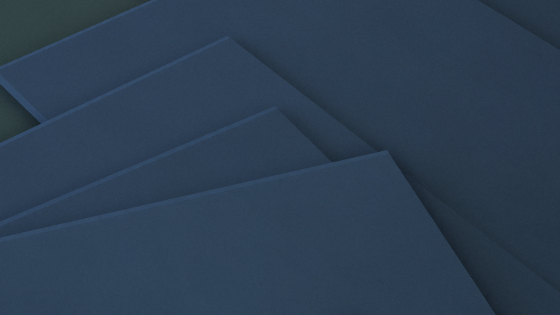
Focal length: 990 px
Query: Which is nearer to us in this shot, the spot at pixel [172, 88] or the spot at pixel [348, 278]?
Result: The spot at pixel [348, 278].
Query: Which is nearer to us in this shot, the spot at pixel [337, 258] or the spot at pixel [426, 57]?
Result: The spot at pixel [337, 258].
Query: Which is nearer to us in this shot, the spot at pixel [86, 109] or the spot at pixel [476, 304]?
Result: The spot at pixel [476, 304].
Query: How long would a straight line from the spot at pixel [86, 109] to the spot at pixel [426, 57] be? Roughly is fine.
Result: 16 centimetres.
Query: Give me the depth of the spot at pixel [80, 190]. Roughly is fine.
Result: 37 centimetres.
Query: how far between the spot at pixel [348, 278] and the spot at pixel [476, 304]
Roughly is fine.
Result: 5 centimetres.
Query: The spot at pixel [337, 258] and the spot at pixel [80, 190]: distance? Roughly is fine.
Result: 10 centimetres.
